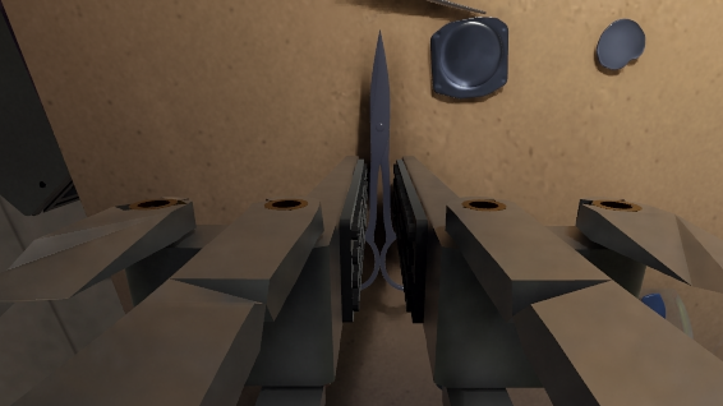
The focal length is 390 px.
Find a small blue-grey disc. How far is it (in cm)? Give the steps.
Location: (627, 37)
Edge pixels: (607, 26), (629, 59)
Apparent size = √((629 - 607)² + (59 - 26)²) = 40 px
Actual size ≈ 1.3 cm
Depth = focal length × actual size / apparent size = 390 × 1.3 / 40 = 12.7 cm
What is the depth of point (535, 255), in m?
0.036
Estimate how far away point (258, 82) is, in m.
0.134
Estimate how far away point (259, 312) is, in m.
0.029
